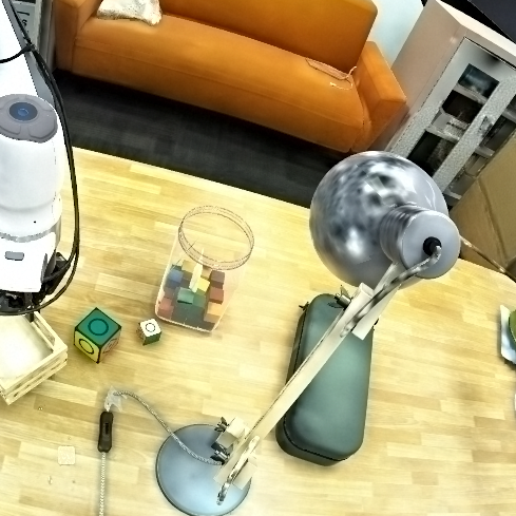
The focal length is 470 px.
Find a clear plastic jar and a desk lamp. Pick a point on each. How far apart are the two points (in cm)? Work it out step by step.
Clear plastic jar: at (213, 265), depth ≈ 68.7 cm
Desk lamp: at (354, 220), depth ≈ 41.6 cm
Difference in the image plane ≈ 12.8 cm
Depth difference = 68.7 - 41.6 = 27.1 cm
Straight-line distance = sqrt(difference in the image plane^2 + depth difference^2) = sqrt(12.8^2 + 27.1^2) = 30.0 cm
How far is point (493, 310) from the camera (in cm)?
110.8
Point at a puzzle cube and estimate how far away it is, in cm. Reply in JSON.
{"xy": [102, 336], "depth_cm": 71.3}
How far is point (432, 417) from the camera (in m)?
0.850
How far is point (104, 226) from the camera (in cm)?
91.8
